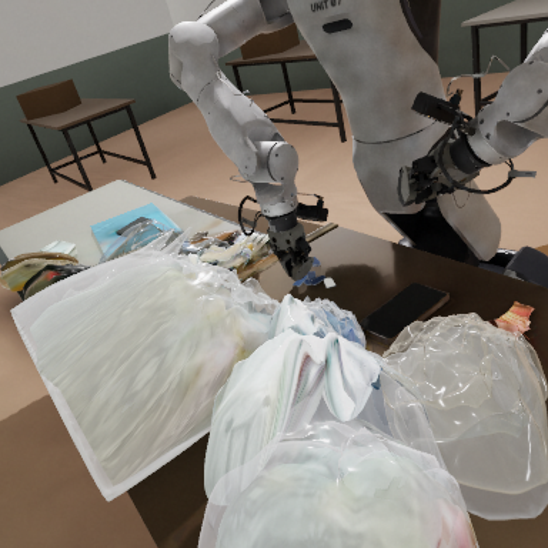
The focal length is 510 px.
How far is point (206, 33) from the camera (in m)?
1.04
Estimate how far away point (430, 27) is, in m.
1.02
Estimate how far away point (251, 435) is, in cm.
56.1
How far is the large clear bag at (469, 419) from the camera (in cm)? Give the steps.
Real size ≈ 17.3 cm
Edge pixels: (396, 429), (546, 409)
Size in the image = √((546 − 396)² + (429 − 409)²) = 151 px
Depth = focal length × real size / size in the image = 510 × 17.3 / 151 = 58.4 cm
